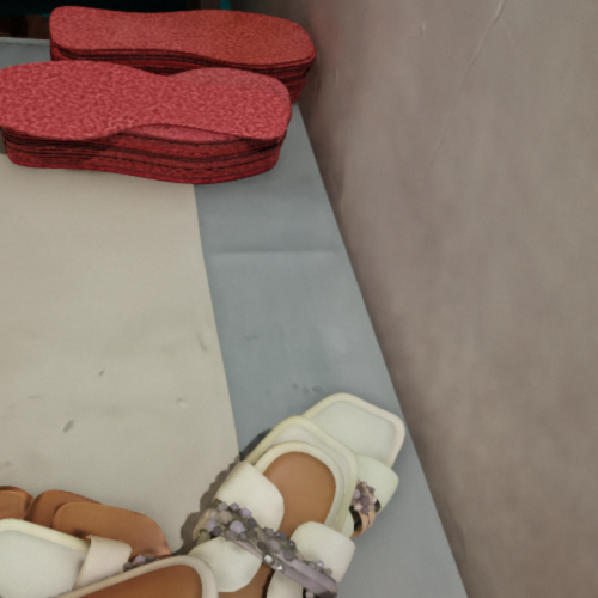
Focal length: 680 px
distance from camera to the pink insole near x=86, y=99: 57 cm
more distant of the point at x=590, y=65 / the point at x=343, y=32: the point at x=343, y=32
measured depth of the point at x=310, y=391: 52 cm
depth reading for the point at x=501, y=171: 39 cm
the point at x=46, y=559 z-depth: 39 cm
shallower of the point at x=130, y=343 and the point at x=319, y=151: the point at x=130, y=343
